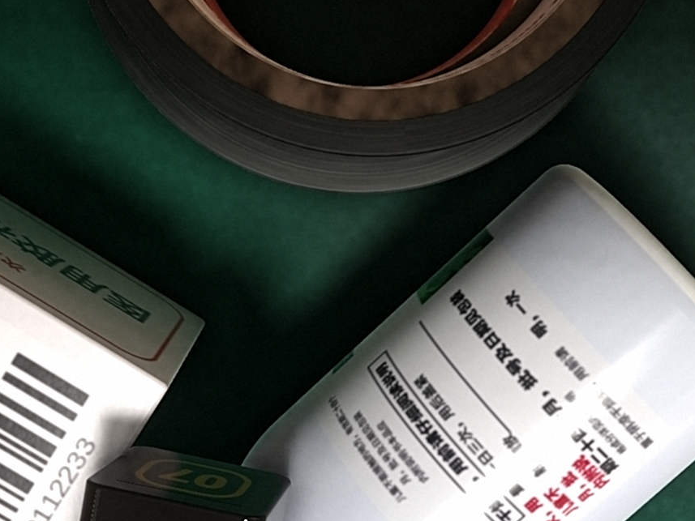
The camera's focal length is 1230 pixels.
Question: Estimate how far from the lens point x=304, y=18 is. (in inches) Leave out the unit.
Answer: 6.0

Question: Identify whichever of point x=113, y=155 and point x=284, y=101 lies farther from the camera.
Answer: point x=113, y=155

Question: distance point x=669, y=403 and point x=284, y=101
(in inches) Leave out the unit.
Answer: 1.9

Question: Work out how far point x=368, y=368 is from point x=511, y=47. (in inches) Leave out the unit.
Answer: 1.5

Question: Find the depth of point x=669, y=403. (in inches) Leave out the unit.
Answer: 4.8

Question: Say the depth of point x=511, y=47. (in inches) Leave out the unit.
Answer: 4.6

Question: Measure point x=113, y=155 to point x=304, y=18, straight line. (in inches) Leave out the unit.
Answer: 1.2

Question: What's the distance from my viewpoint to point x=368, y=368, in inches? Leave out the unit.
Answer: 5.2

